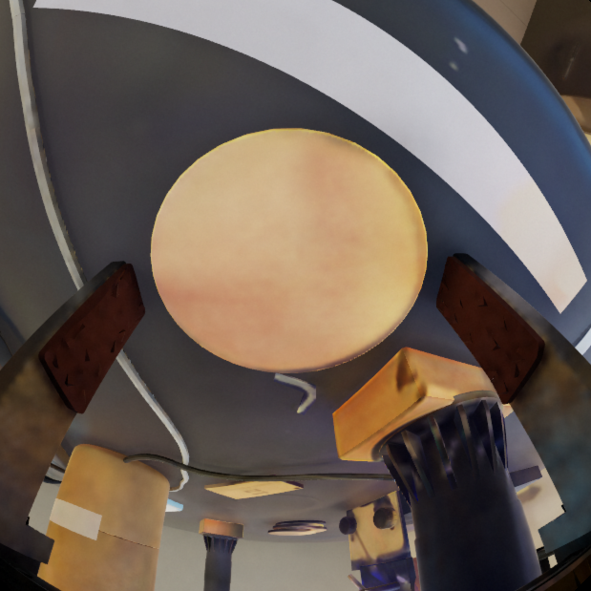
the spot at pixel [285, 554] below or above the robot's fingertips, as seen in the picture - below
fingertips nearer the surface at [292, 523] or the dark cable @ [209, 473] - the dark cable @ [209, 473]
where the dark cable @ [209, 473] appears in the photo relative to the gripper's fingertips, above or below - below
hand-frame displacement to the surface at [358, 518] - right by 69mm, then down by 283mm, then forward by 11mm
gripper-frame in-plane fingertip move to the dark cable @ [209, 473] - left by 50mm, then down by 131mm
